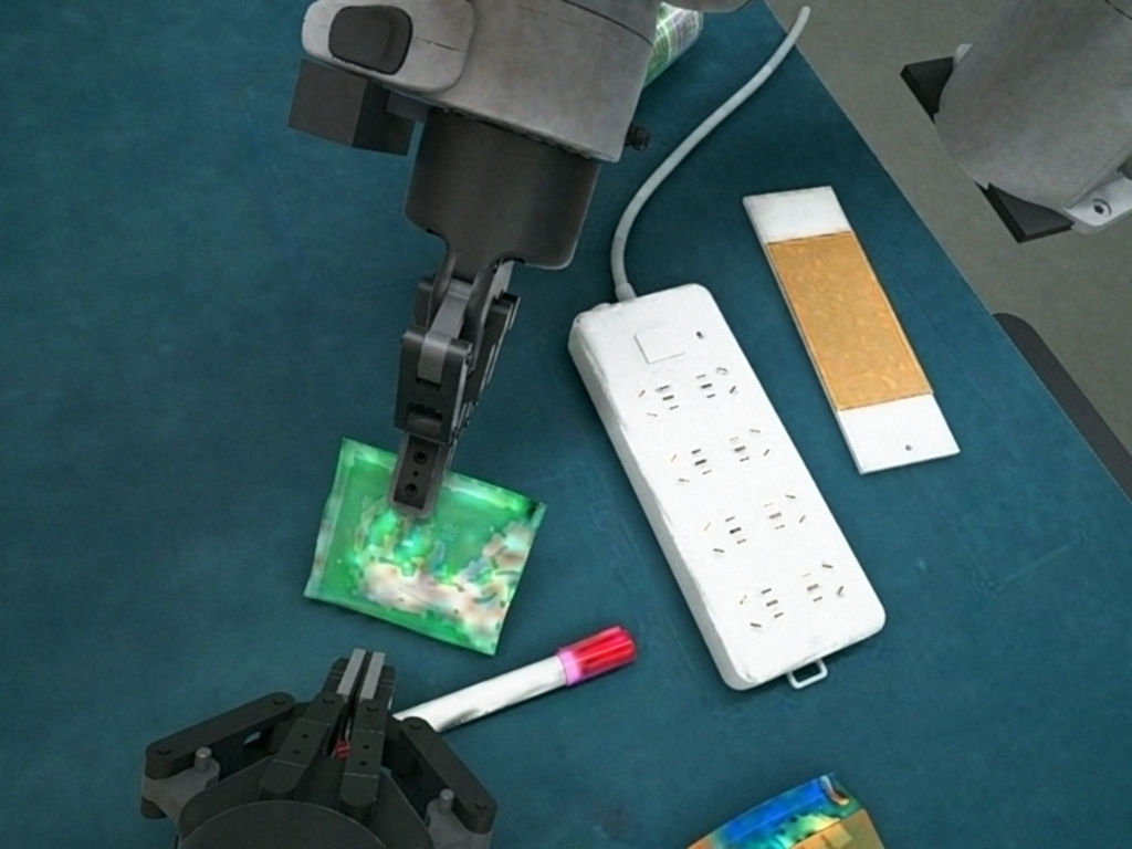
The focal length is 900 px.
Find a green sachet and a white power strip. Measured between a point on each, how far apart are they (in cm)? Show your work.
Green sachet: at (384, 570), depth ≈ 42.8 cm
White power strip: at (660, 390), depth ≈ 50.3 cm
Offset across the image ≈ 16.6 cm
Depth offset = 50.3 - 42.8 = 7.5 cm
Total distance = √(offset across the image² + depth offset²) = √(16.6² + 7.5²) = 18.2 cm
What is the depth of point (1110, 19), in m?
0.548
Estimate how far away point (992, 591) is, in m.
0.512
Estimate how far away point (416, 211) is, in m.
0.359
